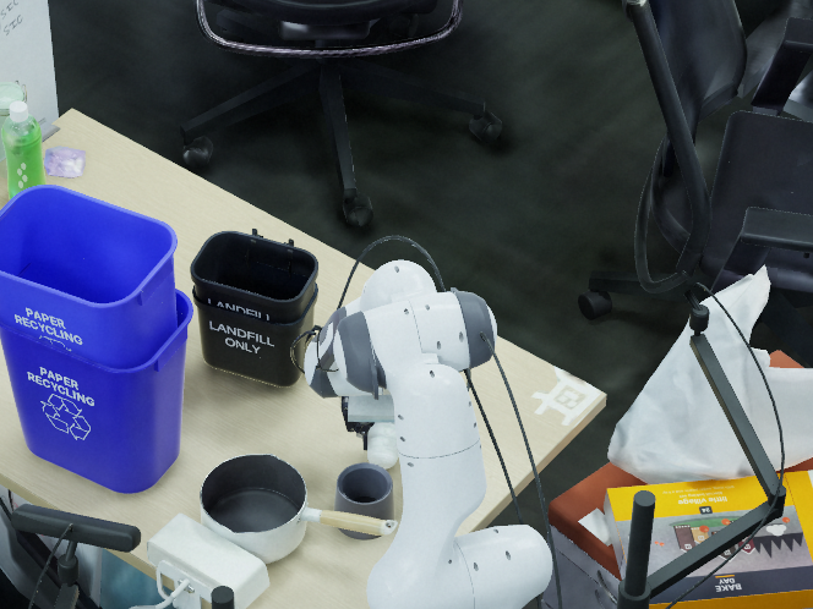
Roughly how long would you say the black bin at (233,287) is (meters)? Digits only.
0.20
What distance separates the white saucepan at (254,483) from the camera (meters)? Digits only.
4.40
